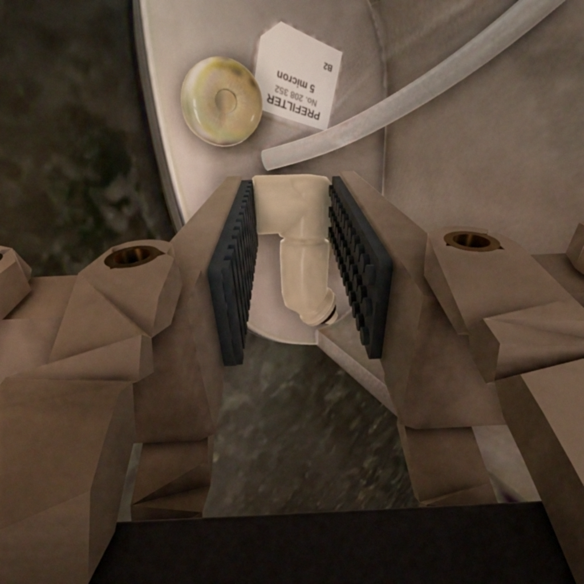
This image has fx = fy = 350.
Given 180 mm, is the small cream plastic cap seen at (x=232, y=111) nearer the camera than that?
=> Yes.
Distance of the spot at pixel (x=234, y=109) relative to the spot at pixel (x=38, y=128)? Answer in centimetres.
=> 7.9 cm.
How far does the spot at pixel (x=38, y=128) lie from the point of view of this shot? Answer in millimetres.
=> 123 mm.
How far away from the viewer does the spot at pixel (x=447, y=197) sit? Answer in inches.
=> 4.5 in.
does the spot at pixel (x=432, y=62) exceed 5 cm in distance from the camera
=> Yes.
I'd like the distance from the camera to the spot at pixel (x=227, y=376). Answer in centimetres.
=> 18.8 cm.
